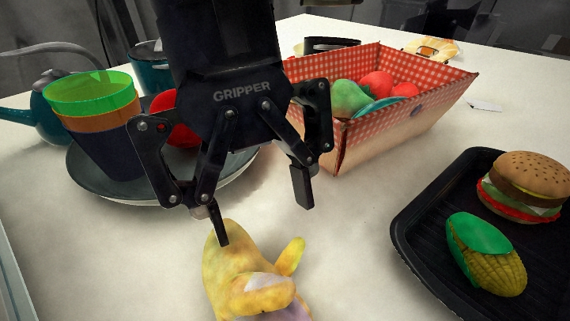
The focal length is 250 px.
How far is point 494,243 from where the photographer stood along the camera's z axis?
0.696ft

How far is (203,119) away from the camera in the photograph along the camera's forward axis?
6.25 inches

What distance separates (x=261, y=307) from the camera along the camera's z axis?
14.5 cm

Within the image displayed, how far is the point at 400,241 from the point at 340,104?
235 mm

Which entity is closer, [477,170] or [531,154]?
[531,154]

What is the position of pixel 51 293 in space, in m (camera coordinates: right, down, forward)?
(-0.204, 0.116, 0.214)

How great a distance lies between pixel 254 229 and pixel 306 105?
0.14m

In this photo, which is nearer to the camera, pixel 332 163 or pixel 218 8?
pixel 218 8

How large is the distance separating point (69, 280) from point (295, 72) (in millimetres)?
364

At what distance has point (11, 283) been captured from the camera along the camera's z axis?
0.17 m

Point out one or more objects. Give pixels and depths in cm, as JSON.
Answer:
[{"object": "toy corn", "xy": [466, 235], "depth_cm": 22.7}, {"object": "orange cup", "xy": [111, 118], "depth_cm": 24.4}, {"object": "toy burger", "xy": [545, 184], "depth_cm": 24.8}, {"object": "green cup", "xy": [103, 93], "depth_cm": 28.9}]

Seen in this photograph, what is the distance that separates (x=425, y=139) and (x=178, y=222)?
0.38 m

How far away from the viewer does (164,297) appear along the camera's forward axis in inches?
8.45

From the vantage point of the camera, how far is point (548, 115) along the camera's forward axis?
1.558 feet

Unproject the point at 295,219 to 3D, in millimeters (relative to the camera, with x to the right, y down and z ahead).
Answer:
(11, 66, 281)

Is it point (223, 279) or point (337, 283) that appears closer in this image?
point (223, 279)

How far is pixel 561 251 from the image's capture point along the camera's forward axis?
258 millimetres

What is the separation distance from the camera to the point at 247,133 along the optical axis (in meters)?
0.17
